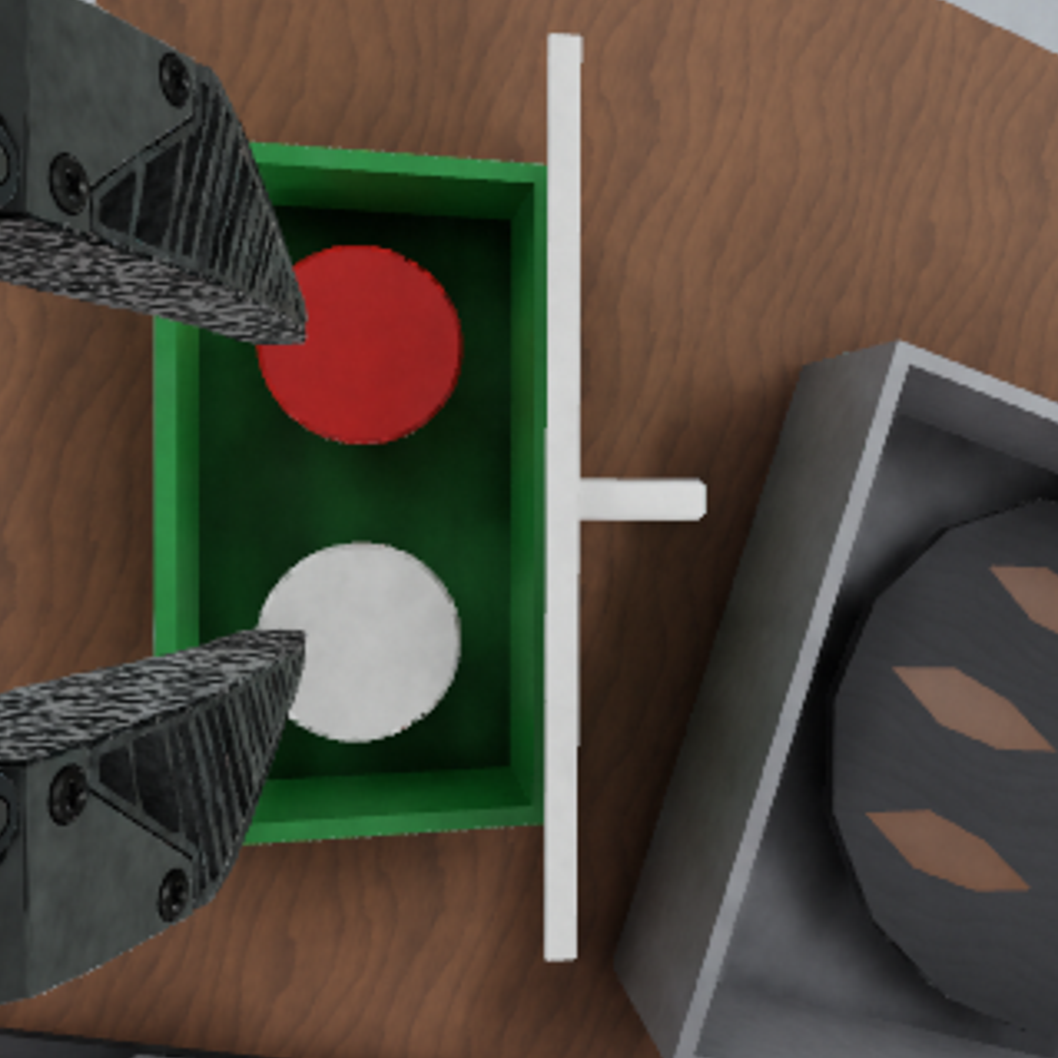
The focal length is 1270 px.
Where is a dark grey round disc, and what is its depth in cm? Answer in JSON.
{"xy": [1053, 737], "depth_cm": 32.2}
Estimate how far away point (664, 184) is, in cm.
31.1
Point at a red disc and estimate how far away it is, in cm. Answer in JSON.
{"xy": [366, 339], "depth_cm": 25.5}
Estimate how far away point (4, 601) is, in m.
0.271
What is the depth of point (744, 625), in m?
0.298
